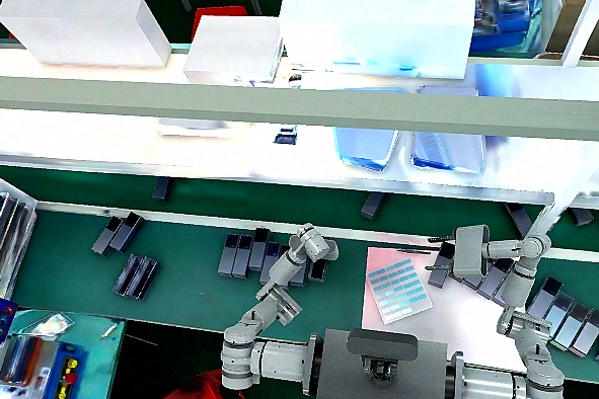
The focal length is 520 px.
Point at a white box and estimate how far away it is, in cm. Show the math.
Location: (340, 47)
Edges: (282, 37), (471, 39)
Apparent span = sqrt((471 - 282)^2 + (39 - 37)^2) = 189 px
Real span: about 55.8 cm
Distance = focal length * real span / apparent span = 520 * 55.8 / 189 = 153.5 cm
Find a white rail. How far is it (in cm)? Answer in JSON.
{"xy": [56, 208], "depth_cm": 225.8}
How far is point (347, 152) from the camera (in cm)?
156.6
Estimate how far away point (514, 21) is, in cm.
211.9
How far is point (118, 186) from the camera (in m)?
2.266
